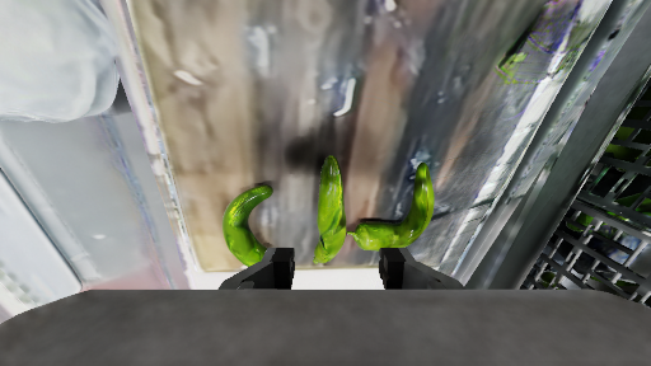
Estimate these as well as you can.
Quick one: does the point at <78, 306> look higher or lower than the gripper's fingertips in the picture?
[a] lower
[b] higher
[a]
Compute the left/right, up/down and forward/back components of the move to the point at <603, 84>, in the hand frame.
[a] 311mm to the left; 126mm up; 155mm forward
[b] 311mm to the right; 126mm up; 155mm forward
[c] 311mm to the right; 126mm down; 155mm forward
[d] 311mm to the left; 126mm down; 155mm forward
[b]
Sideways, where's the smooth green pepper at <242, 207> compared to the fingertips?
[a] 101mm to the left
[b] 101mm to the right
[a]
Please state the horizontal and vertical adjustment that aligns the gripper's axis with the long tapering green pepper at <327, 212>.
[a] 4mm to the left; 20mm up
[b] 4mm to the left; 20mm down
[b]
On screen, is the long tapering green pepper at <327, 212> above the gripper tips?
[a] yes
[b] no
[a]
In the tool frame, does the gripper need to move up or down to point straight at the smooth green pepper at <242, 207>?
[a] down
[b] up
[a]
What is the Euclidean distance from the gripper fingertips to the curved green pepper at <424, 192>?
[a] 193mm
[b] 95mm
[a]
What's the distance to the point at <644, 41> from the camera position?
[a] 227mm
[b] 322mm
[a]
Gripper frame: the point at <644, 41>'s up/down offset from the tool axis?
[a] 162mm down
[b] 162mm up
[b]
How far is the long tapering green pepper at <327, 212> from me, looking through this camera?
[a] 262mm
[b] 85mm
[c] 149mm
[a]
